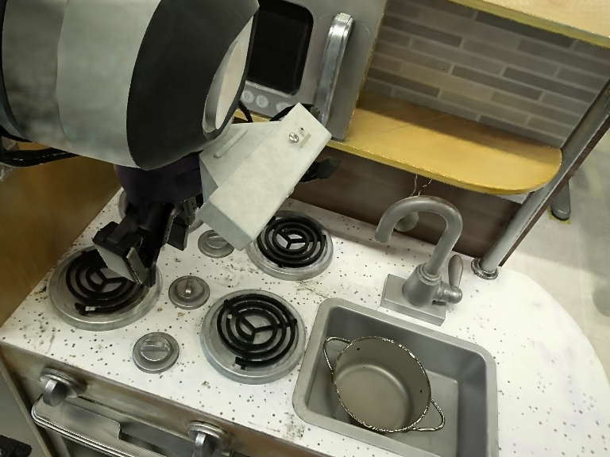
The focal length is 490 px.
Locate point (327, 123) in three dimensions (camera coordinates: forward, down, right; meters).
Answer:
(0.519, -0.113, 0.024)

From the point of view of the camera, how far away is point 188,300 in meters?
0.635

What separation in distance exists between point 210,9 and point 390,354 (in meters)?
0.583

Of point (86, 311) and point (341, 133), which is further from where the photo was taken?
point (86, 311)

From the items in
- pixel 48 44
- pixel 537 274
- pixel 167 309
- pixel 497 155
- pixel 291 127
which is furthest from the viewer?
pixel 537 274

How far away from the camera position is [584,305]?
157.5 centimetres

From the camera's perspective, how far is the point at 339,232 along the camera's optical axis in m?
0.785

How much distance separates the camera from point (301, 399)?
0.577m

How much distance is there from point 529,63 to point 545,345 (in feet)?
1.316

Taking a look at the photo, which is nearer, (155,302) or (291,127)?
(291,127)

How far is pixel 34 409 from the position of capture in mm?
639

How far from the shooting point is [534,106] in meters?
0.585

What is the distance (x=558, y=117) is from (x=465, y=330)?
0.312 m

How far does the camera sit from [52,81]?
16.8cm

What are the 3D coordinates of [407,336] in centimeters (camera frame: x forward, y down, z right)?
(68.4, 15.2, 14.5)

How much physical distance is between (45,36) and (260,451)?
0.552 meters

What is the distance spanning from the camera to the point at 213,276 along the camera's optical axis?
678 millimetres
